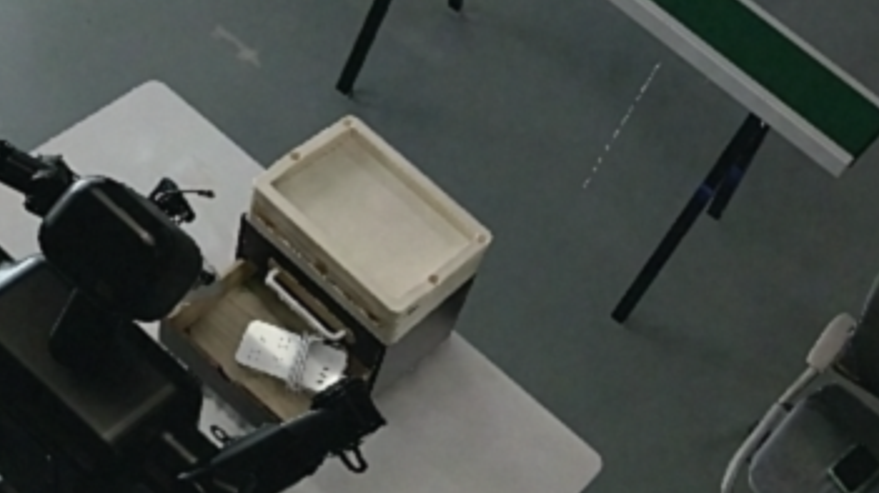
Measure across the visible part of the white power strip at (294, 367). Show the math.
True span ~ 11.2 cm
Opposite edges: (288, 392), (303, 333)
Span in the image = sqrt((303 - 288)**2 + (392 - 333)**2) = 61 px
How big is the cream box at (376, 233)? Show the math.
True span ~ 36.9 cm
Opposite edges: (288, 154), (447, 297)
Span in the image = sqrt((447 - 288)**2 + (297 - 154)**2) = 214 px
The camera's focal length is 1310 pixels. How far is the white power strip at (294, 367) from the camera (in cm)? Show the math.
Depth = focal length * true span / span in the image = 1310 * 11.2 / 61 = 240.5 cm
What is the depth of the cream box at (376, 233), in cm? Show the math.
Depth = focal length * true span / span in the image = 1310 * 36.9 / 214 = 225.9 cm
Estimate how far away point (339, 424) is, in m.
1.785
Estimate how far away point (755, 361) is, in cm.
364.2
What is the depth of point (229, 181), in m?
2.563
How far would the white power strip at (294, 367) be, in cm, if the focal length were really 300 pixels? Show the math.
Depth = focal length * true span / span in the image = 300 * 11.2 / 61 = 55.1 cm
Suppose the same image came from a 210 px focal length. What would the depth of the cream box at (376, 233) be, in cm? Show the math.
Depth = focal length * true span / span in the image = 210 * 36.9 / 214 = 36.2 cm
